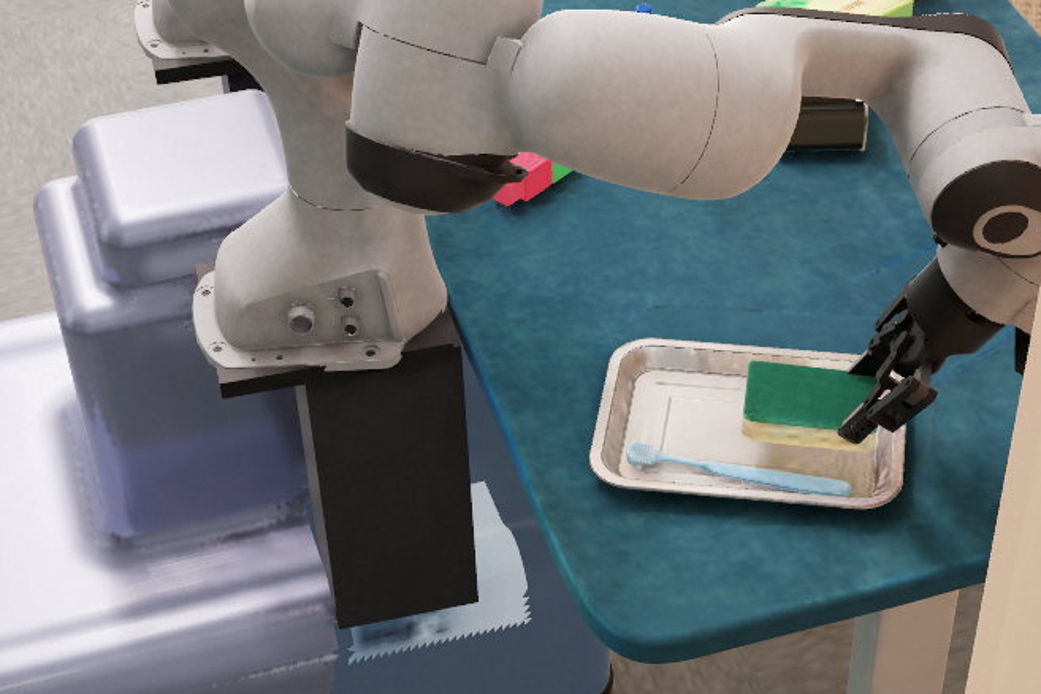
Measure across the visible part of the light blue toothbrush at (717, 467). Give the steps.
Real size ≈ 18.6 cm
Opposite edges: (625, 451), (850, 492)
Size in pixels = sqrt((850 - 625)^2 + (492 - 451)^2) = 229 px
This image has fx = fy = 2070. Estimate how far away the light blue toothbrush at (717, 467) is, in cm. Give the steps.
Depth = focal length * real size / size in pixels = 2070 * 18.6 / 229 = 168.1 cm
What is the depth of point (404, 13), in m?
1.279
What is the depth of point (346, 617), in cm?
201.9
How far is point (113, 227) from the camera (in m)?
1.903
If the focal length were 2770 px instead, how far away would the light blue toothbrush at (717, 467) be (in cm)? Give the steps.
Depth = focal length * real size / size in pixels = 2770 * 18.6 / 229 = 225.0 cm
